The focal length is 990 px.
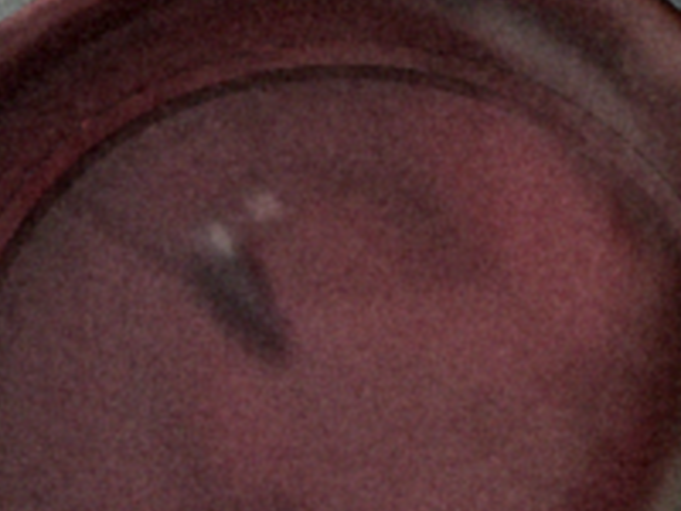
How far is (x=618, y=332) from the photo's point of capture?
5.72 inches

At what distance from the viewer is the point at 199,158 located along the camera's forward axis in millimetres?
143

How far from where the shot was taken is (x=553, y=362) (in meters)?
0.144

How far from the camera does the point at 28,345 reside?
0.451ft

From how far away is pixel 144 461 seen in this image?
0.451ft

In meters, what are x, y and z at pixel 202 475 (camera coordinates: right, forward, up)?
(-0.020, 0.138, -0.031)

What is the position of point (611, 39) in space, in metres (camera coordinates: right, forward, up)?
(0.038, 0.145, 0.031)

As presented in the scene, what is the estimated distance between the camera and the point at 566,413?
144 millimetres

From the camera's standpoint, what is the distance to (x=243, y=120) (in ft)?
0.473

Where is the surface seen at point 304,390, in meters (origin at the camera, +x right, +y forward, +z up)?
(-0.006, 0.140, -0.019)

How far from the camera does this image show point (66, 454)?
0.448ft

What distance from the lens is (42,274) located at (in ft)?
0.455
